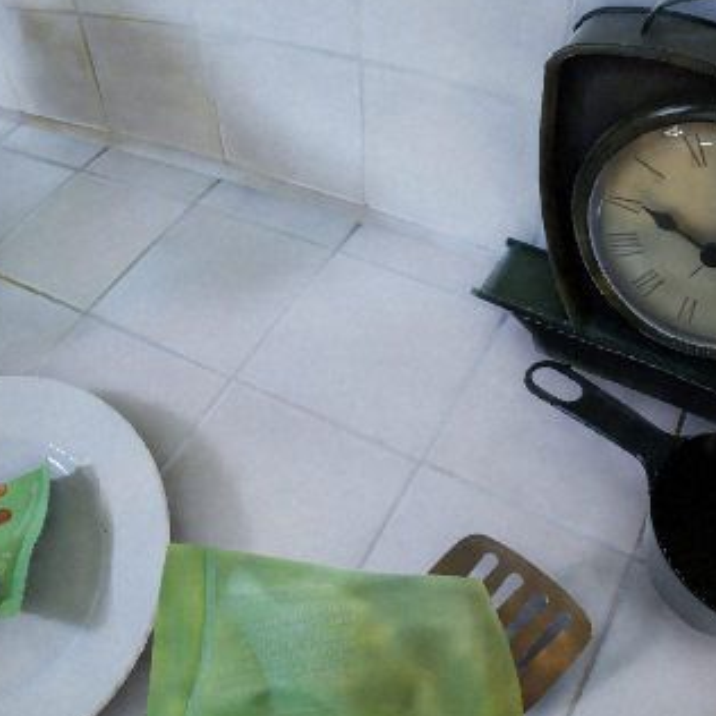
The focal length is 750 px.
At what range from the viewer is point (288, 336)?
0.41 metres

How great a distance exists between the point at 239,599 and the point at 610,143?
0.761 feet

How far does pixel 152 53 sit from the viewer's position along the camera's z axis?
1.505ft

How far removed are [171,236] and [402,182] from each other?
0.15 m

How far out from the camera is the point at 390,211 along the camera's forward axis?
0.46 metres

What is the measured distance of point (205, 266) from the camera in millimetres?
451

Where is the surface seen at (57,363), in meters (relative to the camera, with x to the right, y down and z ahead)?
(-0.173, 0.001, 0.407)

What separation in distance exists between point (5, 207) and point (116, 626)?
0.35m

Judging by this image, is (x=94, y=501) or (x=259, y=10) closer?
(x=94, y=501)

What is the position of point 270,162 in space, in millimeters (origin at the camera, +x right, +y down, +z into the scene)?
(-58, -131, 483)

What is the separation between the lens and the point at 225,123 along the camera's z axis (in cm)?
47.7

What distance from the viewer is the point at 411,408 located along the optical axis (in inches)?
14.93

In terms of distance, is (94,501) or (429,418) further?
(429,418)

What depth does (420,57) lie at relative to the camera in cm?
36.8

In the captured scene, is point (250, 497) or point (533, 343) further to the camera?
point (533, 343)

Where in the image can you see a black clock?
[714,266]

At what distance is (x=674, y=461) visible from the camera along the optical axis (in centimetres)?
31.0

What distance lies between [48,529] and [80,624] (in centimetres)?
5.5
